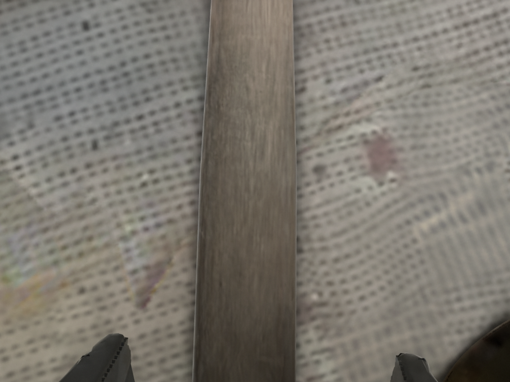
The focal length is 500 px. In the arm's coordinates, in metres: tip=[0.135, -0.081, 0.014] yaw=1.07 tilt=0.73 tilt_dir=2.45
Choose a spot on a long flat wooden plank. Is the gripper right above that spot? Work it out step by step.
Long flat wooden plank: at (248, 173)
Spot straight below the gripper: (235, 323)
Gap right in the image ≈ 0.001 m
Gap up in the image ≈ 0.047 m
Image right, in the arm's axes = (cos(yaw), sin(yaw)) = (cos(1.07), sin(1.07)) = (0.480, 0.877)
Image up, in the arm's axes = (-sin(yaw), cos(yaw)) = (-0.877, 0.480)
Move = gap right · image right + gap up · image up = 0.001 · (0.480, 0.877) + 0.047 · (-0.877, 0.480) = (-0.041, 0.023) m
Target = tip + move = (0.135, -0.081) + (-0.041, 0.023) = (0.094, -0.058) m
Distance to move = √((-0.041)² + 0.023²) = 0.047 m
Lined up (within 0.02 m)? 0.047 ≥ 0.02, so no
